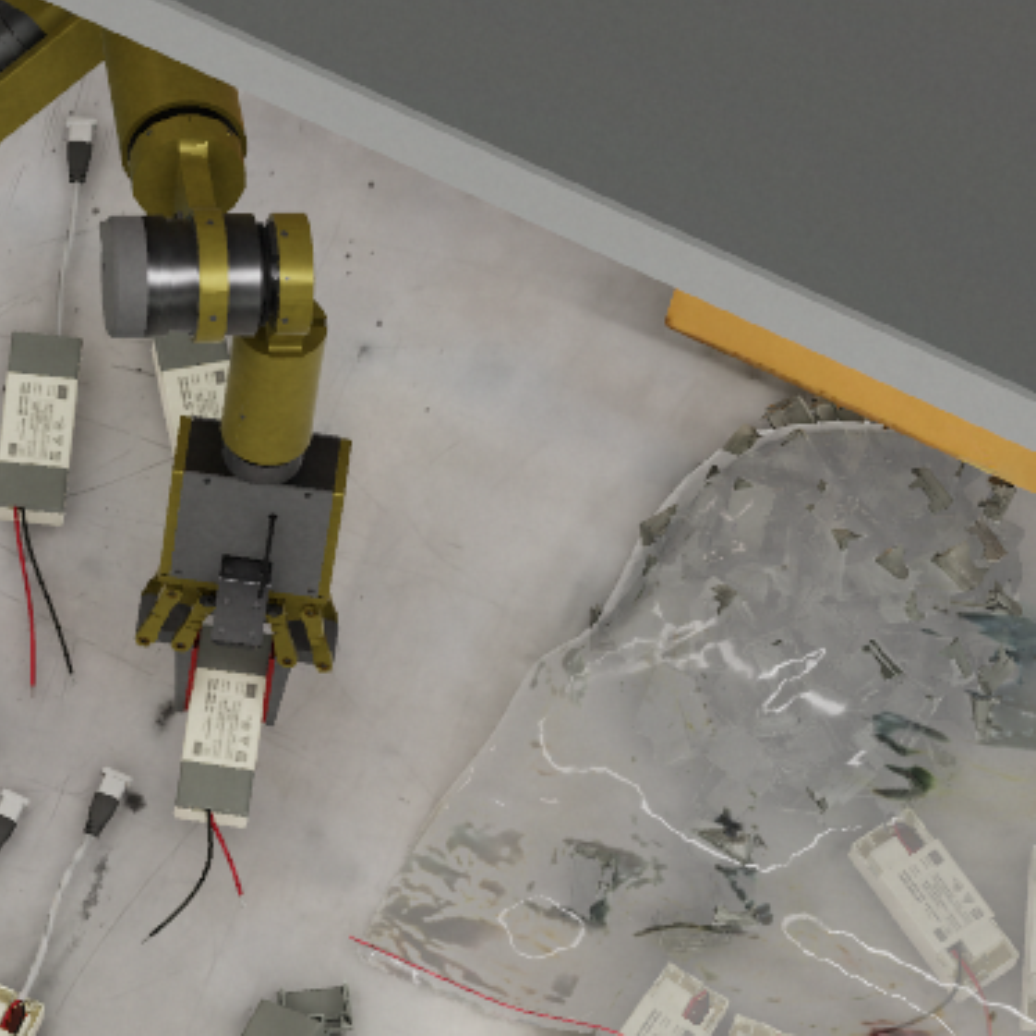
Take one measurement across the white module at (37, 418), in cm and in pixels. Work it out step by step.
Real span ~ 5.2 cm
Edges: (33, 464), (42, 377)
Span in pixels = sqrt((42 - 33)**2 + (464 - 377)**2) = 87 px
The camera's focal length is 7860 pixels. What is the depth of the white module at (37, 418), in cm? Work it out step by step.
Distance = focal length * real span / span in pixels = 7860 * 5.2 / 87 = 469.8 cm
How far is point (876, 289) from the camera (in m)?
2.34
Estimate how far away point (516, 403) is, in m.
4.44
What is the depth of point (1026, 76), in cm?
236.6
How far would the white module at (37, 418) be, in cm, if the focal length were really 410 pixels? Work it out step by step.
Distance = focal length * real span / span in pixels = 410 * 5.2 / 87 = 24.5 cm
